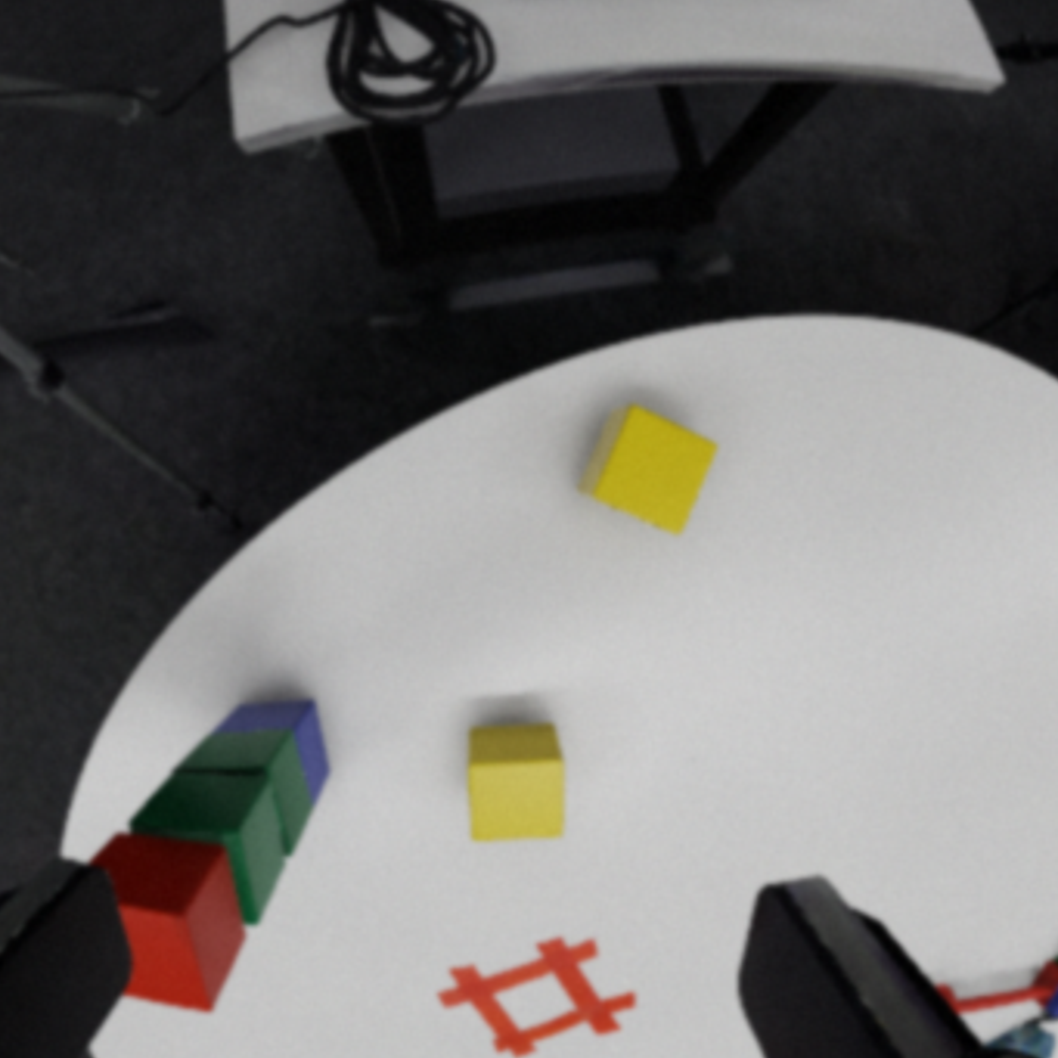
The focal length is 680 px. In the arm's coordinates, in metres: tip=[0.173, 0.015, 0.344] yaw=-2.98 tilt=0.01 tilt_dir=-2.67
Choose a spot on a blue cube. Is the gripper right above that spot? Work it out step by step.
Blue cube: pixel (305, 708)
Spot straight below the gripper: (460, 572)
Gap right in the picture: about -0.086 m
Gap up in the picture: about -0.075 m
Picture right, in the arm's axes = (cos(yaw), sin(yaw)) = (cos(-2.98), sin(-2.98)) = (-0.987, -0.161)
Picture up, in the arm's axes = (-sin(yaw), cos(yaw)) = (0.161, -0.987)
Move = gap right * picture right + gap up * picture up = -0.086 * (-0.987, -0.161) + (-0.075) * (0.161, -0.987) = (0.073, 0.088) m
Target = tip + move = (0.173, 0.015) + (0.073, 0.088) = (0.246, 0.103) m
Distance to move = sqrt(0.073^2 + 0.088^2) = 0.114 m
Lined up (within 0.02 m)? 0.114 >= 0.02, so no
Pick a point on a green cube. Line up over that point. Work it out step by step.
Green cube: pixel (234, 805)
Spot straight below the gripper: (460, 572)
Gap right in the picture: about -0.091 m
Gap up in the picture: about -0.076 m
Picture right, in the arm's axes = (cos(yaw), sin(yaw)) = (cos(-2.98), sin(-2.98)) = (-0.987, -0.161)
Picture up, in the arm's axes = (-sin(yaw), cos(yaw)) = (0.161, -0.987)
Move = gap right * picture right + gap up * picture up = -0.091 * (-0.987, -0.161) + (-0.076) * (0.161, -0.987) = (0.078, 0.090) m
Target = tip + move = (0.173, 0.015) + (0.078, 0.090) = (0.251, 0.105) m
Distance to move = sqrt(0.078^2 + 0.090^2) = 0.119 m
Lined up already (within 0.02 m)? 0.119 >= 0.02, so no
